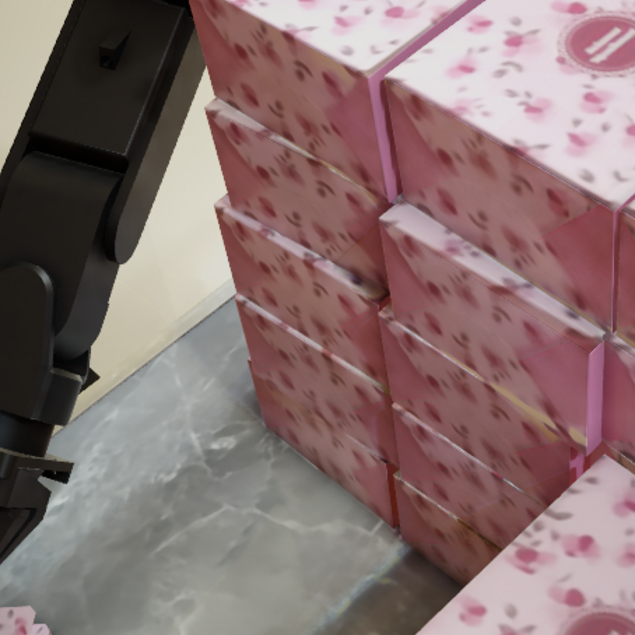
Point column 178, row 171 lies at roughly 212.8cm from the camera.
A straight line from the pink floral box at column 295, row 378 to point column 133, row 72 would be 19.7cm long.
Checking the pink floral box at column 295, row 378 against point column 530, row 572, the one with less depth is point column 530, row 572.
